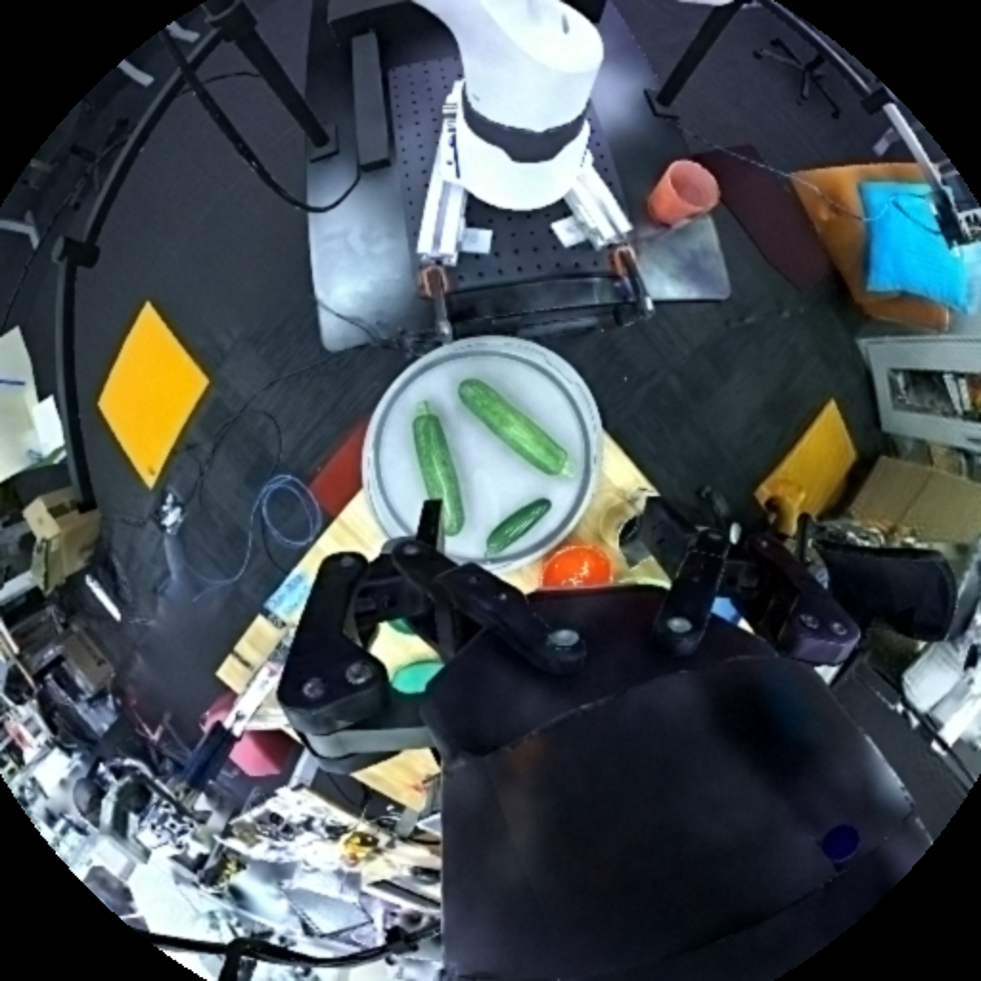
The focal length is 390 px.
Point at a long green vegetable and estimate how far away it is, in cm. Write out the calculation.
Position in the image: (430, 433)
Opposite edges: (419, 402), (455, 535)
Apparent size = √((455 - 419)² + (535 - 402)²) = 138 px
True size ≈ 18.6 cm
Distance = focal length × true size / apparent size = 390 × 18.6 / 138 = 52.6 cm
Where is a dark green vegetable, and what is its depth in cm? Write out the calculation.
Position in the image: (535, 512)
Opposite edges: (488, 547), (548, 500)
Apparent size = √((548 - 488)² + (547 - 500)²) = 76 px
True size ≈ 10.7 cm
Distance = focal length × true size / apparent size = 390 × 10.7 / 76 = 54.9 cm
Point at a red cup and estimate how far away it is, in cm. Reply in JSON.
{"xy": [683, 188], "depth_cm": 39.1}
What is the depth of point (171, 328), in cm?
115.8
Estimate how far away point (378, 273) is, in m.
0.454
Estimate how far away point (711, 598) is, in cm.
8.1
